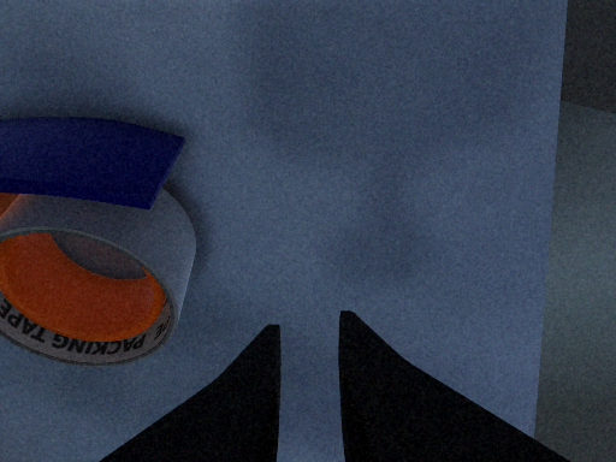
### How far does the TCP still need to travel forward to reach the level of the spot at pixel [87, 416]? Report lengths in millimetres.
147 millimetres

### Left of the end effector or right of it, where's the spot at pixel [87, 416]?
left

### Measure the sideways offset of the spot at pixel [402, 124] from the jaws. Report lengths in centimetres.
right: 4 centimetres

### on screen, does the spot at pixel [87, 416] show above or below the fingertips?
below

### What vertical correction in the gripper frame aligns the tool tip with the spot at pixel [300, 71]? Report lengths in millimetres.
up: 49 millimetres

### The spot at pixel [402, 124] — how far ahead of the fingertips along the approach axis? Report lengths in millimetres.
108 millimetres

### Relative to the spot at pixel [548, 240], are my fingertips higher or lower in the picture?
lower

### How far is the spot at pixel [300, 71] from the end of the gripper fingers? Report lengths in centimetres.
12 centimetres

